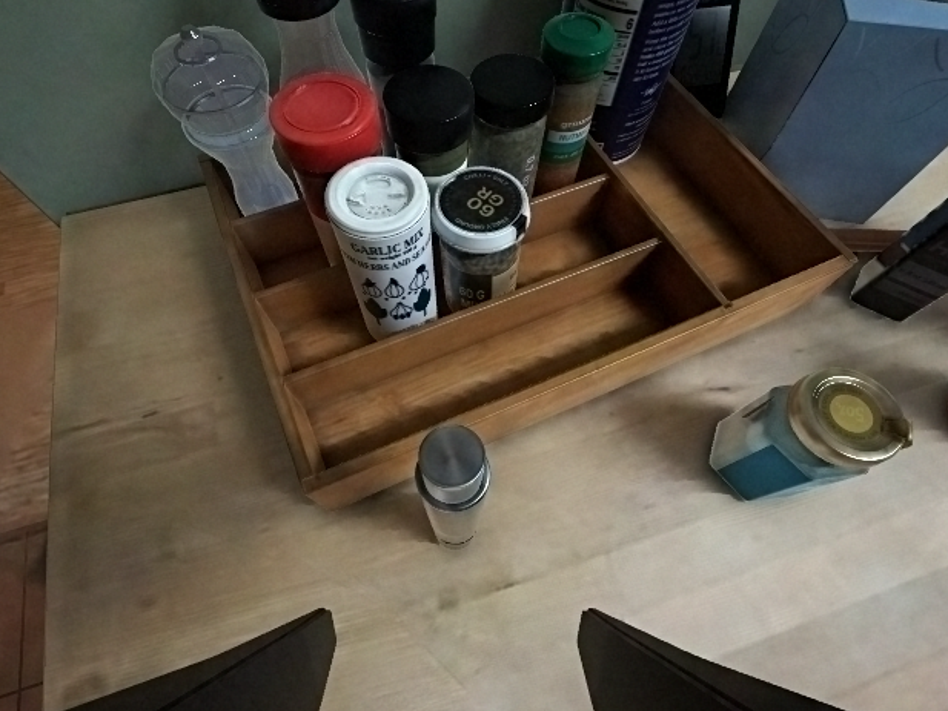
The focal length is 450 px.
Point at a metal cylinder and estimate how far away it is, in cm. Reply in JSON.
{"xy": [441, 473], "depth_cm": 12.9}
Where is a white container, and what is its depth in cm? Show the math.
Pixel: (383, 263)
Endpoints: (344, 259), (430, 229)
Size in the image = sqrt((430 - 344)**2 + (259 - 229)**2) = 91 px
Physical size ~ 4.8 cm
Depth = focal length * physical size / size in the image = 450 * 4.8 / 91 = 23.7 cm
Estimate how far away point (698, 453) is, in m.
0.29
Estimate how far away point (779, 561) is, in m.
0.27
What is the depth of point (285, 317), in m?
0.30
